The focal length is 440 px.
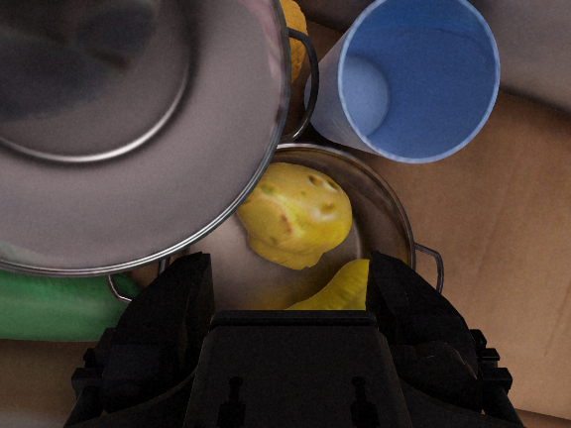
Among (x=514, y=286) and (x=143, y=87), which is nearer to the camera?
(x=143, y=87)

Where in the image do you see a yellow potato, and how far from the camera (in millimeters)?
(282, 233), 154 millimeters

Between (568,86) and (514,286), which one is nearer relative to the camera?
(568,86)

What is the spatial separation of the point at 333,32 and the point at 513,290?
0.486ft

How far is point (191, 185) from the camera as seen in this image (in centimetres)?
13.8

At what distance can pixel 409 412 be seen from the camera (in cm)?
7.8

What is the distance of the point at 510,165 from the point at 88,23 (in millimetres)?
182

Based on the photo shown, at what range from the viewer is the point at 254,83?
0.415 feet

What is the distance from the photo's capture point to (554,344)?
22.2 cm

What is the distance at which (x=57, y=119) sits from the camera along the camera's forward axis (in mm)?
151

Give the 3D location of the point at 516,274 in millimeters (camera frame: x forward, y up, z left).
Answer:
(212, -30, -112)

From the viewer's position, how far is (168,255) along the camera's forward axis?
12.0 centimetres

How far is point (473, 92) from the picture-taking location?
0.434 feet

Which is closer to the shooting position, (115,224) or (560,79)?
(115,224)

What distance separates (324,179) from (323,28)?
0.219ft

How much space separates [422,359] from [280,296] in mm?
107

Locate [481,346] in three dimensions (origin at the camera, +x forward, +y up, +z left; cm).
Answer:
(10.2, -3.1, -4.6)

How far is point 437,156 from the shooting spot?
12.4 cm
